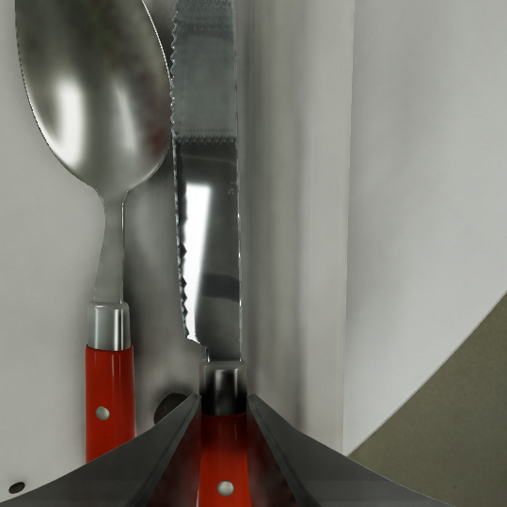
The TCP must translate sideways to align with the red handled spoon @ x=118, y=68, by 3 cm left.
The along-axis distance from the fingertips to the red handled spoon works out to 4 cm.
